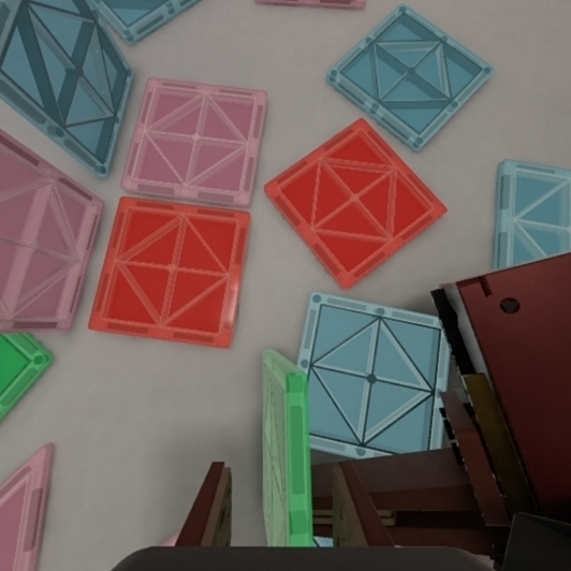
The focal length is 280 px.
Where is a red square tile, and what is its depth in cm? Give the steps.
Position in the image: (167, 253)
Edge pixels: (104, 261), (241, 280)
Apparent size = sqrt((241 - 104)**2 + (280 - 261)**2) = 138 px
True size ~ 7.5 cm
Depth = focal length * true size / apparent size = 280 * 7.5 / 138 = 15.2 cm
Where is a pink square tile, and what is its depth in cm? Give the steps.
Position in the image: (167, 148)
Edge pixels: (133, 133), (259, 149)
Apparent size = sqrt((259 - 133)**2 + (149 - 133)**2) = 127 px
True size ~ 7.6 cm
Depth = focal length * true size / apparent size = 280 * 7.6 / 127 = 16.8 cm
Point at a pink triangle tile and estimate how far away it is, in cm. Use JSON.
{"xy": [4, 545], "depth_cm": 12.8}
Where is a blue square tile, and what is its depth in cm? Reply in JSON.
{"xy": [74, 99], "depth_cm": 13.7}
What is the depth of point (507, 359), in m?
0.078
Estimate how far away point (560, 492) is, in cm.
7.2
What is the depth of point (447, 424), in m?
0.103
